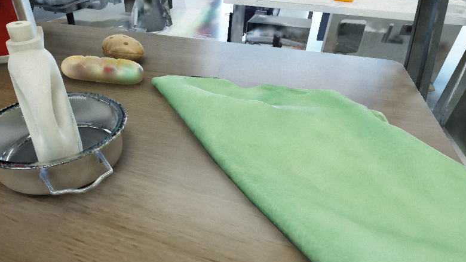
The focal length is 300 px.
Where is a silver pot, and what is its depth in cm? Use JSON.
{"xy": [2, 152], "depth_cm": 22.1}
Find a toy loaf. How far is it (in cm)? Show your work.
Location: (116, 76)
Edges: (61, 65), (143, 73)
Size in the image = sqrt((143 - 61)^2 + (73 - 65)^2) = 82 px
Physical size: about 9.7 cm
Depth = focal length * physical size / size in the image = 300 * 9.7 / 82 = 35.5 cm
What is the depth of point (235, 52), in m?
0.44
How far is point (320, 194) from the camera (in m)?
0.19
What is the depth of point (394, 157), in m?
0.21
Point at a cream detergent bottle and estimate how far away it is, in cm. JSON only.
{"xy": [46, 111], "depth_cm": 17.1}
